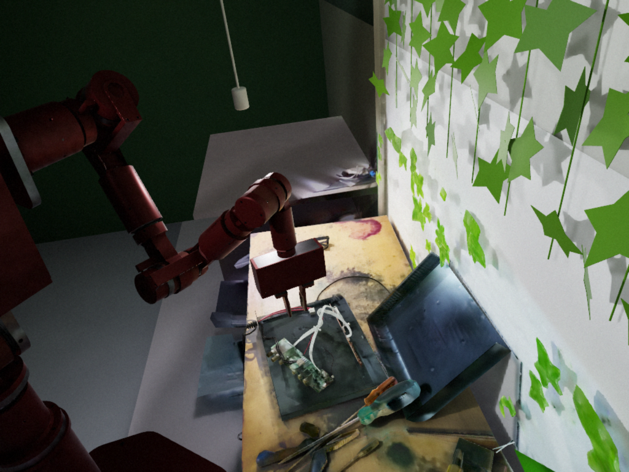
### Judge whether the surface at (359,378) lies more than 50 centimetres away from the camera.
Yes

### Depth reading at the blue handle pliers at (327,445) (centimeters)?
About 74.0 centimetres

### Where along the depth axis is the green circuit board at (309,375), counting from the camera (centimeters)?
About 83.2 centimetres

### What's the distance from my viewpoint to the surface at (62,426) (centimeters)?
About 85.9 centimetres

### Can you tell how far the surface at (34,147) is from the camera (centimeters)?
About 69.5 centimetres

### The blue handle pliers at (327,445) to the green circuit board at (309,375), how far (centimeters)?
About 13.3 centimetres

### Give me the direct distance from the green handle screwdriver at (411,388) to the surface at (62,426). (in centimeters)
About 68.1 centimetres

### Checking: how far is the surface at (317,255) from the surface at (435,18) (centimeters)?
About 49.3 centimetres

